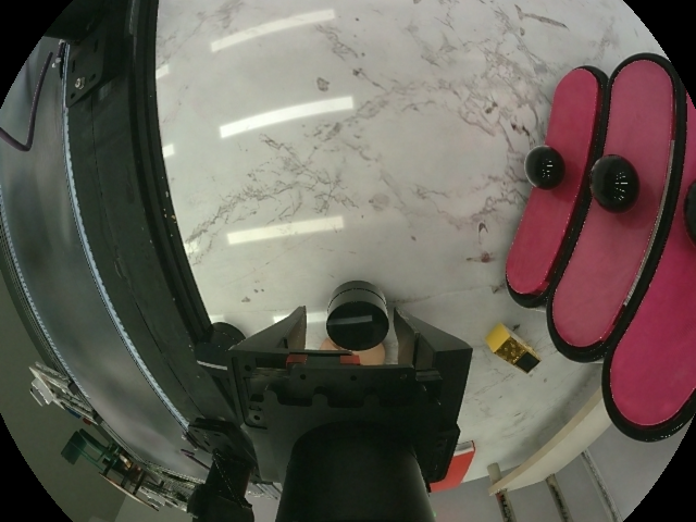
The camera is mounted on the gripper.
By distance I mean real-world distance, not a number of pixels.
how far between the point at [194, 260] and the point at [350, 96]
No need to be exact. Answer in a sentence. The distance is about 18 centimeters.
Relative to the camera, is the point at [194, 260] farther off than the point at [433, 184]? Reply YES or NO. YES
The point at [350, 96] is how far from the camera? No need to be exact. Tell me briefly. 15 centimeters from the camera.
